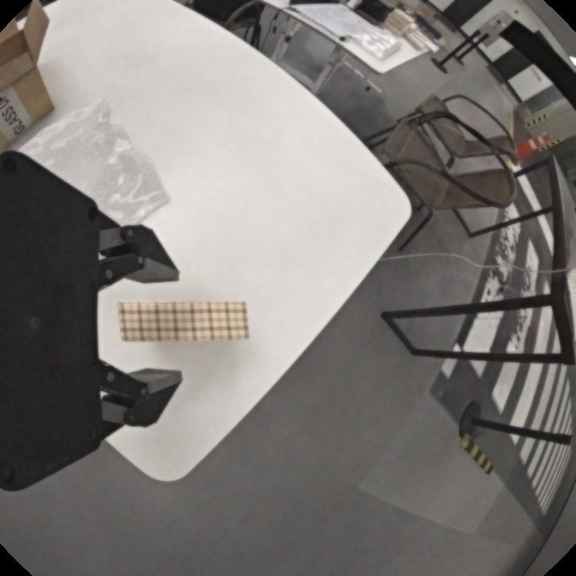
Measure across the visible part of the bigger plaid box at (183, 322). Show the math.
Physical span ≈ 3.0 cm
Opposite edges: (183, 301), (183, 341)
Span in the image = 341 − 301 = 40 px
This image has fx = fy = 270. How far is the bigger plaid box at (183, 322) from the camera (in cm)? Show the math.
Distance = focal length × physical span ÷ span in the image = 270 × 3.0 ÷ 40 = 20.2 cm
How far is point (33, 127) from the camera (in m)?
0.225
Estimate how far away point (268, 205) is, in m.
0.342
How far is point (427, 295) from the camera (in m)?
1.481
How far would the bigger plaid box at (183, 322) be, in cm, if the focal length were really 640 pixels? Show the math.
Distance = focal length × physical span ÷ span in the image = 640 × 3.0 ÷ 40 = 48.0 cm
